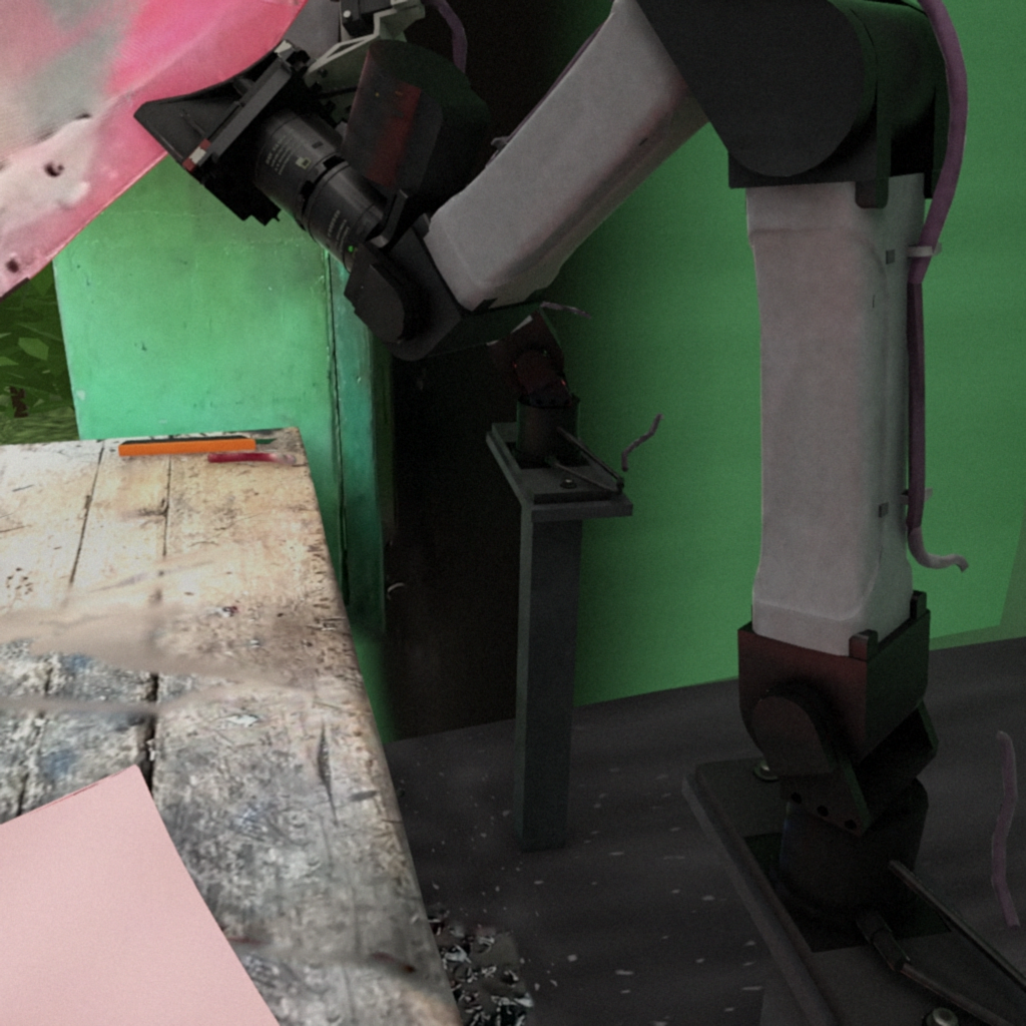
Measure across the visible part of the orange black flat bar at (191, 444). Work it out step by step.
Actual size ≈ 15.4 cm
Edge pixels: (118, 448), (274, 440)
Apparent size = sqrt((274 - 118)^2 + (448 - 440)^2) = 156 px
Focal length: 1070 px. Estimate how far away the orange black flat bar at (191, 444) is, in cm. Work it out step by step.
Distance = focal length * actual size / apparent size = 1070 * 15.4 / 156 = 105.6 cm
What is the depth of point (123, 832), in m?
0.51
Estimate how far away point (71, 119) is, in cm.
69.7
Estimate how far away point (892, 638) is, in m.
0.47
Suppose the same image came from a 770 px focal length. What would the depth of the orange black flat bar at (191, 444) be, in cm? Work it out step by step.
Distance = focal length * actual size / apparent size = 770 * 15.4 / 156 = 76.0 cm
